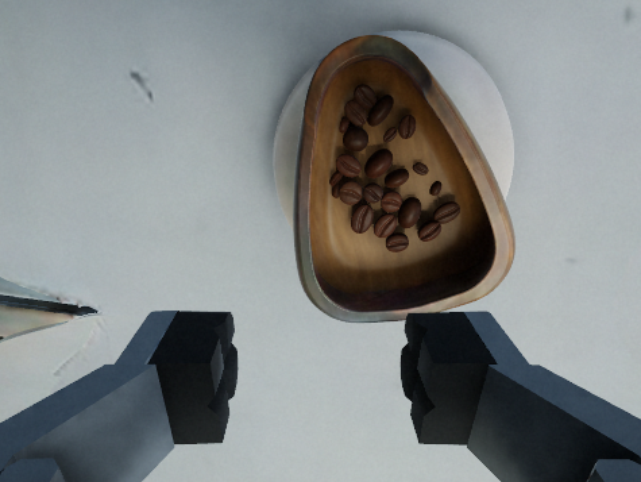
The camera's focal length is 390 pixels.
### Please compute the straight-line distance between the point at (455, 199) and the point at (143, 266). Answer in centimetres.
19.4 cm.

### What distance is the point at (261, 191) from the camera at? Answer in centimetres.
21.8 cm.

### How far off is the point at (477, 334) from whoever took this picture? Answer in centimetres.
6.4 cm.

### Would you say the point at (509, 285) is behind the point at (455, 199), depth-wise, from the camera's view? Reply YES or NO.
YES.

